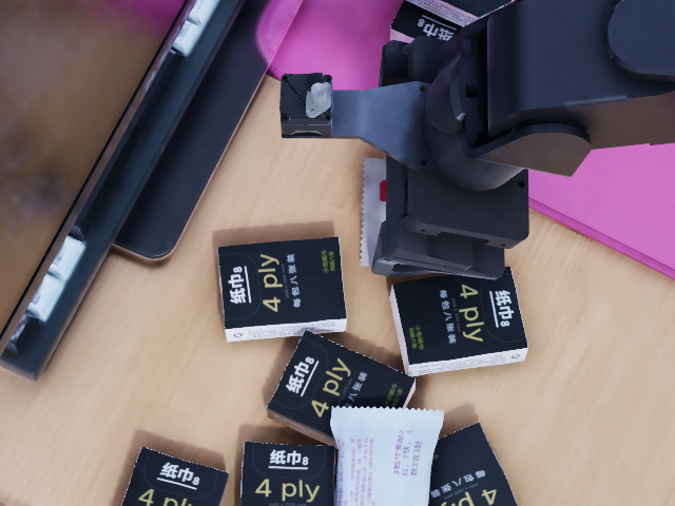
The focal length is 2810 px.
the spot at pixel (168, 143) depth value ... 1.5 meters
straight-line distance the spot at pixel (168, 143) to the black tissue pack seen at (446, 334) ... 0.2 meters
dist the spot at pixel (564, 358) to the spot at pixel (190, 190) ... 0.2 meters
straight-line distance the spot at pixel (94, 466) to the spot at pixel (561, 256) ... 0.3 meters
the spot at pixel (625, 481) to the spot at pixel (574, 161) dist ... 0.2 meters
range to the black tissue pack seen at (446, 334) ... 1.5 meters
